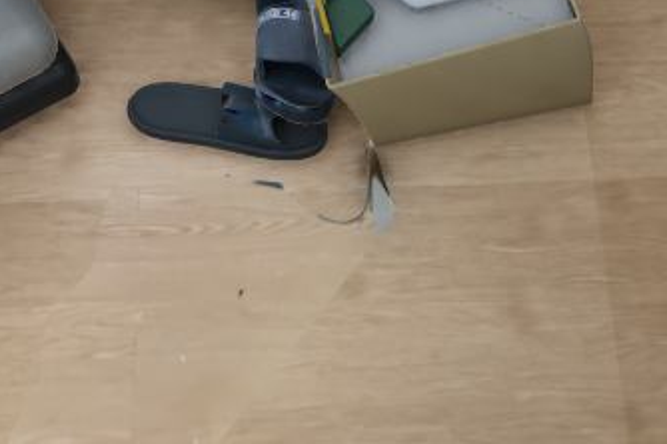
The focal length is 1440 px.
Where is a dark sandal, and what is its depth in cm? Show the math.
Pixel: (240, 121)
Endpoints: (130, 99), (329, 135)
Apparent size = √((329 − 130)² + (135 − 99)²) = 202 px
Real size ≈ 27.3 cm
Depth = focal length × real size ÷ apparent size = 1440 × 27.3 ÷ 202 = 194.6 cm
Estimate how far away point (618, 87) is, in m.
1.943
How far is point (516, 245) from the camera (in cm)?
183.8
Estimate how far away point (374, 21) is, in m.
1.831
